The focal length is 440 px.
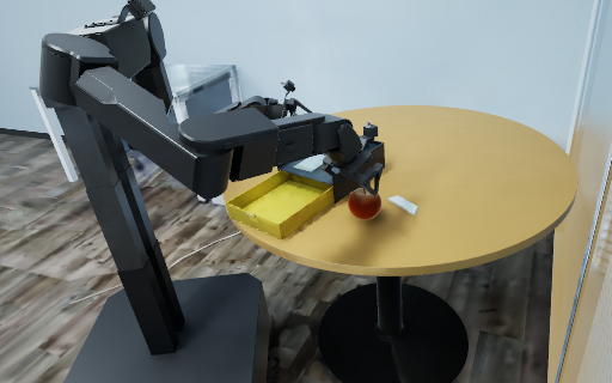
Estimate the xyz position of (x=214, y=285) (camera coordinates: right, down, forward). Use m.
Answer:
(-0.354, 0.363, 1.720)

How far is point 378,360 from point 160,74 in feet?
3.975

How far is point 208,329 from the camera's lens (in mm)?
1519

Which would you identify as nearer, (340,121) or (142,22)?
(340,121)

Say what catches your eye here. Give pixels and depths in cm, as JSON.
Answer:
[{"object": "white slanted slab", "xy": [395, 200], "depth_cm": 114.7}, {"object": "red apple", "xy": [357, 199], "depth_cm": 106.2}, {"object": "yellow drawer", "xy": [275, 210], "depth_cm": 117.8}]

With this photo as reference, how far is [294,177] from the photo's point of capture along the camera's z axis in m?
1.293

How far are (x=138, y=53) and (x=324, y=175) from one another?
0.557 m

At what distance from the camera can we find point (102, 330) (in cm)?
157.4

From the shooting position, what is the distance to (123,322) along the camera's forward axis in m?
1.598

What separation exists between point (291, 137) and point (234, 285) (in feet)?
3.352

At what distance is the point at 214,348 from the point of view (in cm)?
144.2

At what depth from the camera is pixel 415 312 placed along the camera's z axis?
1790mm

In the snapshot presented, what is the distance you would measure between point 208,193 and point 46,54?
41.6 cm

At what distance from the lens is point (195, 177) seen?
2.297ft

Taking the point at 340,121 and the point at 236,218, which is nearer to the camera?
the point at 340,121

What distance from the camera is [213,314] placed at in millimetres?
1582

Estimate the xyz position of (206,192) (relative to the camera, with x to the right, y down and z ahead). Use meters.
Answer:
(-0.163, 0.001, 0.725)

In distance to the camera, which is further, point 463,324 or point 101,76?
point 463,324
